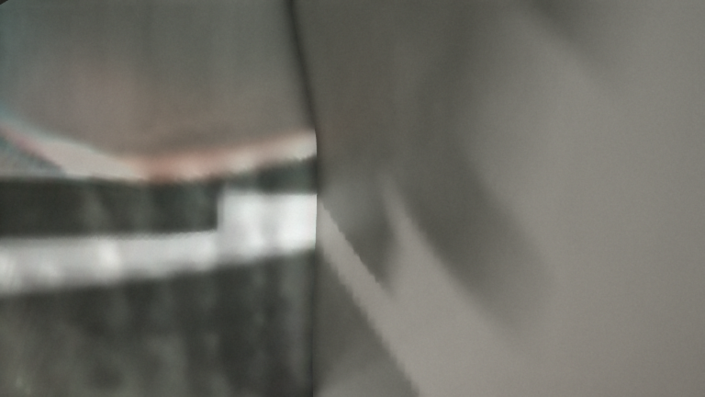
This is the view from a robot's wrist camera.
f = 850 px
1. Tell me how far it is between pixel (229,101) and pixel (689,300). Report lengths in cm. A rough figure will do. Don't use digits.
eight centimetres
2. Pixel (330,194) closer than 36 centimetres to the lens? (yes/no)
yes
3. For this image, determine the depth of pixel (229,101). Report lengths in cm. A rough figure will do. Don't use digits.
fourteen centimetres
